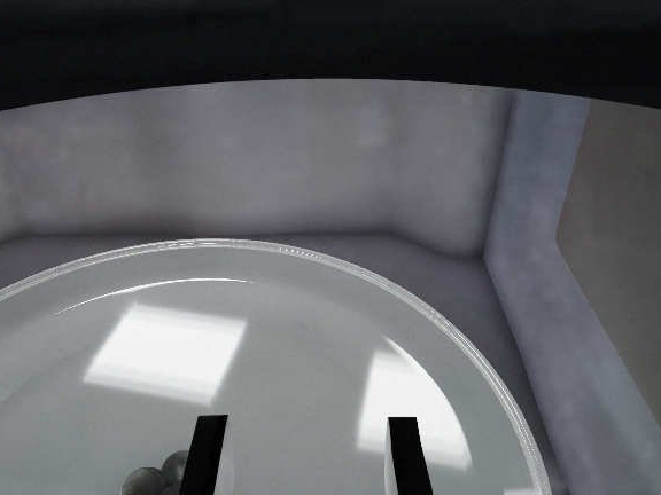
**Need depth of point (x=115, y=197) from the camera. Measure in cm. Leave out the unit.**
30.3

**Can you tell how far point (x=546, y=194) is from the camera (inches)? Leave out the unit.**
9.1

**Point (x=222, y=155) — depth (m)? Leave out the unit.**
0.291

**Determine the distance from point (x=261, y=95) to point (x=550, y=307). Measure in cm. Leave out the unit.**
15.1

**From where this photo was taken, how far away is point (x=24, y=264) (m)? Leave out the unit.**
0.294

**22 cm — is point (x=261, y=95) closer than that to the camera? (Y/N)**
N

